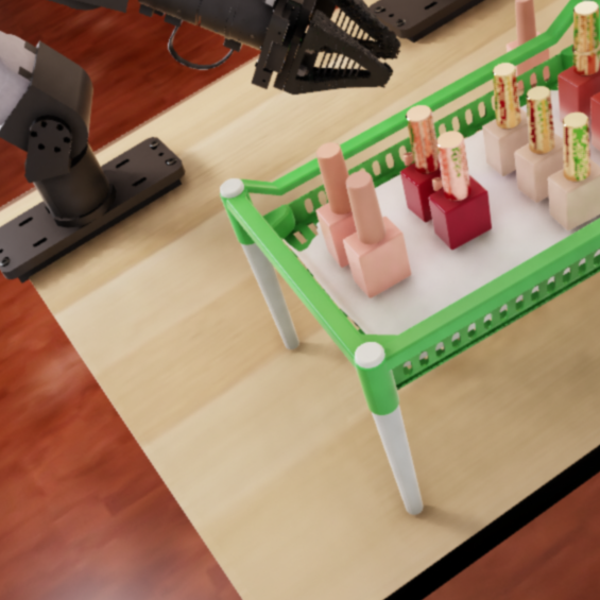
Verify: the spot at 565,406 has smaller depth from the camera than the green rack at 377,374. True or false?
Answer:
false
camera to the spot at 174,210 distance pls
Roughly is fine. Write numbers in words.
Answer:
ninety-two centimetres
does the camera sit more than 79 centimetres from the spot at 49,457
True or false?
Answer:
true
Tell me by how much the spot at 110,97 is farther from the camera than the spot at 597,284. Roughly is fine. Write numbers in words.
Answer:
one hundred seventy-seven centimetres
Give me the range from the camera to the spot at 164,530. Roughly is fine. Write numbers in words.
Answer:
one hundred fifty-six centimetres
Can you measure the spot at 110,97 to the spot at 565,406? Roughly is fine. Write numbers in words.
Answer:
two hundred four centimetres
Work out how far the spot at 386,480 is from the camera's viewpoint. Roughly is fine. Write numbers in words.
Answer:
sixty-six centimetres
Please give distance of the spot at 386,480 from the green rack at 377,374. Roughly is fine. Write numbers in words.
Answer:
sixteen centimetres
